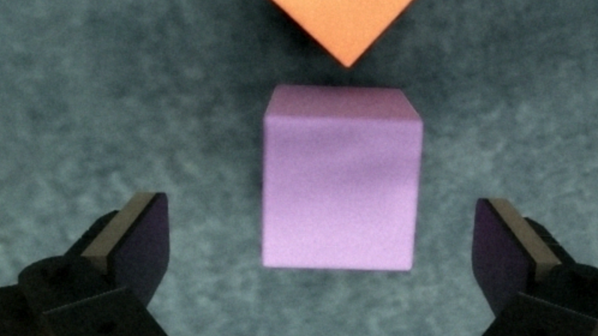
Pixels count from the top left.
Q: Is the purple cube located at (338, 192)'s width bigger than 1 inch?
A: Yes.
